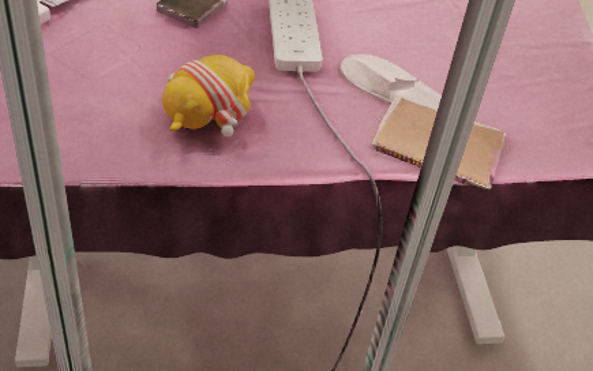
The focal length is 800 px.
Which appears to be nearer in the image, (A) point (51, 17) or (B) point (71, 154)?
(B) point (71, 154)

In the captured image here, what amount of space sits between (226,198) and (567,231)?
67.7 cm

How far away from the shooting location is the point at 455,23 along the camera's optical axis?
5.717 feet

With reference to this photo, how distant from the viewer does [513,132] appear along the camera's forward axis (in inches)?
59.69

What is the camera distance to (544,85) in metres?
1.627

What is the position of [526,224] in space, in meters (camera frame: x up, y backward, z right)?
(-0.074, -1.515, 0.436)

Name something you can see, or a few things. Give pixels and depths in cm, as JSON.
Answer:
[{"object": "white slipper", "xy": [381, 72], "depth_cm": 154.3}, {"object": "white power strip", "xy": [288, 49], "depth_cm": 156.8}, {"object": "yellow plush toy", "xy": [220, 78], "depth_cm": 138.6}]

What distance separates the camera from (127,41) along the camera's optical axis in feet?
5.175

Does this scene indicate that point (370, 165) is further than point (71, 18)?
No

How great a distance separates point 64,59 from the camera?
1.521m

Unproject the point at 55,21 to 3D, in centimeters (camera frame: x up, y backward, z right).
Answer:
(32.8, -159.7, -48.2)

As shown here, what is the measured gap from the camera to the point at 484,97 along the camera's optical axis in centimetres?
157.9

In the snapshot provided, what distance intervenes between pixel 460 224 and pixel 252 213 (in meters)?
0.391

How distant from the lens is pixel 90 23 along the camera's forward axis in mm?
1603

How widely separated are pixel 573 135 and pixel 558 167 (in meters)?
0.103

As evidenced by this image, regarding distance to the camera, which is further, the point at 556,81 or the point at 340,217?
the point at 556,81

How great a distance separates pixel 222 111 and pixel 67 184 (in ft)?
0.942

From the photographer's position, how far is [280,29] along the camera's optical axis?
5.285 ft
